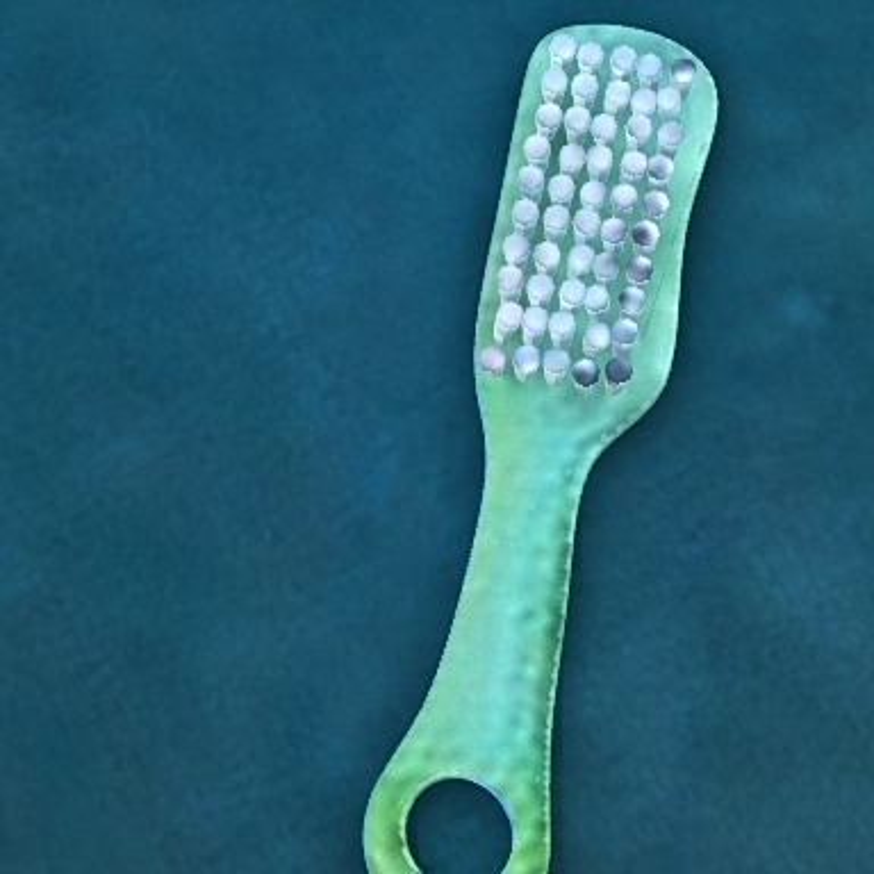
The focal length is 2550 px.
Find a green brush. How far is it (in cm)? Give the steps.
Location: (558, 221)
Opposite edges: (476, 782), (639, 29)
Size in pixels = sqrt((639 - 476)^2 + (782 - 29)^2) = 770 px
Physical size: about 13.6 cm
Distance from the camera = focal length * physical size / size in pixels = 2550 * 13.6 / 770 = 45.0 cm
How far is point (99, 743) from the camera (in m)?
0.437
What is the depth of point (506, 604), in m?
0.440
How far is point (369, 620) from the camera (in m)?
0.443
